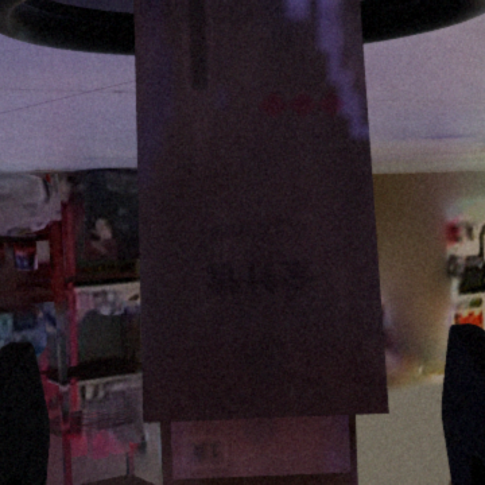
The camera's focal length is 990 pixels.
Q: Which way should the end effector shift to line up with pixel (341, 154), left or right?
A: Right.
Q: whats the distance to pixel (18, 26) from the gripper fingers
A: Approx. 4 in.
